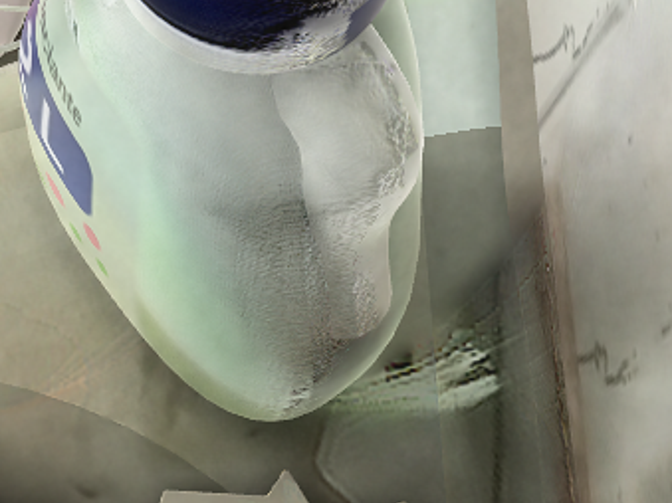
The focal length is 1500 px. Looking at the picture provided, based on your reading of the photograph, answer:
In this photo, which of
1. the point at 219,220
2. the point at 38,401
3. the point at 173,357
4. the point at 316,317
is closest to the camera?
the point at 219,220

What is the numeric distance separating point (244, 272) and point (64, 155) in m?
0.066

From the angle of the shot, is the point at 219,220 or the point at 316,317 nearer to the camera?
the point at 219,220

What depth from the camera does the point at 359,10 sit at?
241 mm

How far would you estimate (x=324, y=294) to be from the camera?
320mm

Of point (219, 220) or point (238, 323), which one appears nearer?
point (219, 220)

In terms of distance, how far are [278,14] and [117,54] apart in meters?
0.053

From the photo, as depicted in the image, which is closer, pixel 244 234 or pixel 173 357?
pixel 244 234

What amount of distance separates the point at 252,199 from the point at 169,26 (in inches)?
1.93

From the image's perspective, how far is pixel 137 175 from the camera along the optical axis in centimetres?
30.3

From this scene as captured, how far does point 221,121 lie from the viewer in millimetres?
266

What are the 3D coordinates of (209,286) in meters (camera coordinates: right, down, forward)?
(-0.027, 0.007, 0.319)

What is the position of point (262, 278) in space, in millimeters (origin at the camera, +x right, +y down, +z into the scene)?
(-15, 5, 308)

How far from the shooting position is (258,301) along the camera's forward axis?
31.7 cm

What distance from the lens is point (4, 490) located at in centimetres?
43.1

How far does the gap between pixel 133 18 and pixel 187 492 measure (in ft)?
0.611

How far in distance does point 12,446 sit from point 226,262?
5.77 inches

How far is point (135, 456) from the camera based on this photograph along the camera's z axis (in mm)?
423

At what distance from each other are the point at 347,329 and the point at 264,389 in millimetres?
36

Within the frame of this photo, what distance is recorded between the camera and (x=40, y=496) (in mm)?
430

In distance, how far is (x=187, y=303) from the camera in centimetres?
33.7

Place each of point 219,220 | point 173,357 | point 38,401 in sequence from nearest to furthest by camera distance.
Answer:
point 219,220 < point 173,357 < point 38,401

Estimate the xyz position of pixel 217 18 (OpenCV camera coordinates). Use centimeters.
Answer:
(-1.9, -3.7, 23.5)
